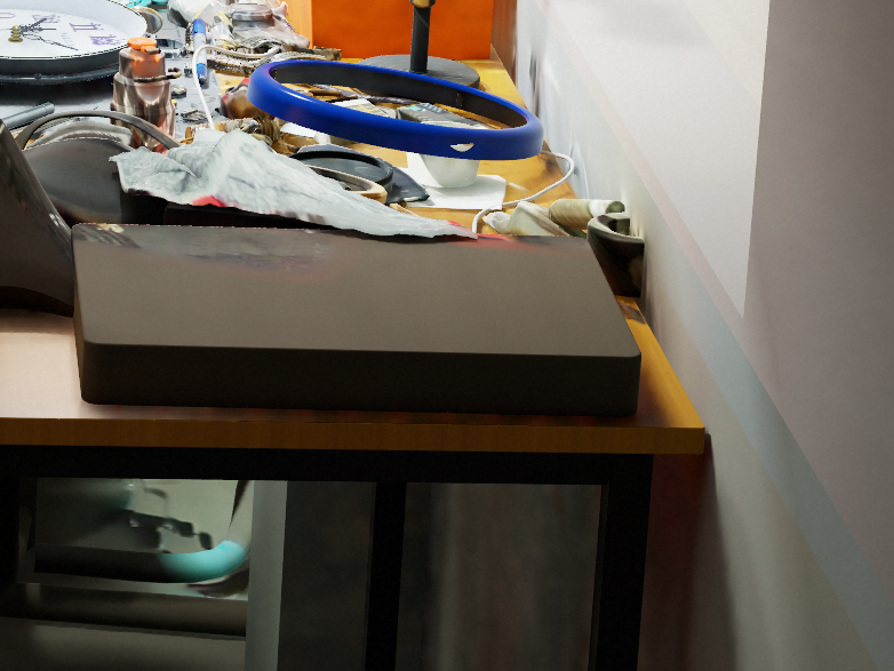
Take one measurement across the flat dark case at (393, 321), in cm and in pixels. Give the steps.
Physical span ≈ 39.5 cm
Opposite edges: (73, 313), (629, 327)
Apparent span = √((629 - 73)² + (327 - 313)²) = 556 px
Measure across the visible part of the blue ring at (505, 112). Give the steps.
Physical span ≈ 24.6 cm
Opposite edges: (249, 80), (542, 139)
Apparent span = √((542 - 249)² + (139 - 80)²) = 299 px
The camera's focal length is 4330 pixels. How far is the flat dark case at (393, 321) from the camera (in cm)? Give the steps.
Distance from the camera = focal length · physical span / apparent span = 4330 · 39.5 / 556 = 307.6 cm
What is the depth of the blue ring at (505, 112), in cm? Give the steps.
Distance from the camera = focal length · physical span / apparent span = 4330 · 24.6 / 299 = 356.2 cm
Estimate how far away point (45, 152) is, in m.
3.434
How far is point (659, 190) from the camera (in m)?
3.207
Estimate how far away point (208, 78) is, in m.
3.781
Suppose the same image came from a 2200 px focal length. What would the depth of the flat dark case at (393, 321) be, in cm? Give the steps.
Distance from the camera = focal length · physical span / apparent span = 2200 · 39.5 / 556 = 156.3 cm
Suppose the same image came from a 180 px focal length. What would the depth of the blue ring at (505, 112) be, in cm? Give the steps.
Distance from the camera = focal length · physical span / apparent span = 180 · 24.6 / 299 = 14.8 cm
